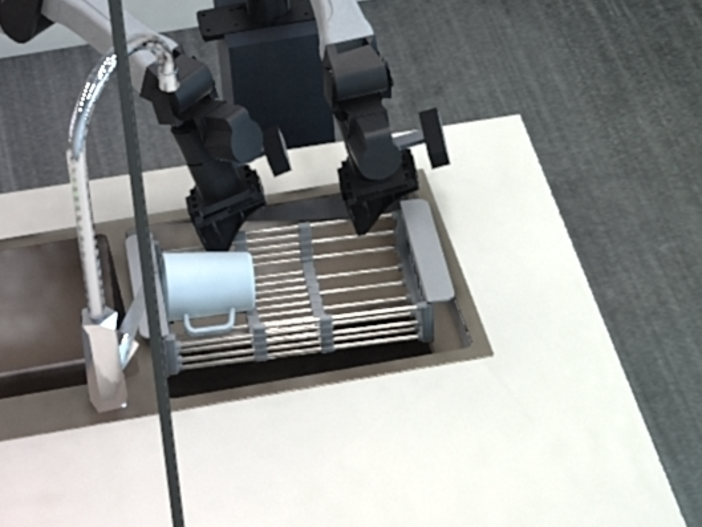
What's the range from the camera to the chrome faucet at (104,345)? (Unit: meters) Digits only.
4.06
What's the camera's distance to the grey dish rack at (426,258)? (Unit: meters) Digits only.
4.31
Is the light blue container at (202,294) nearer to the camera than the point at (658,73), or the other way round?
light blue container at (202,294)
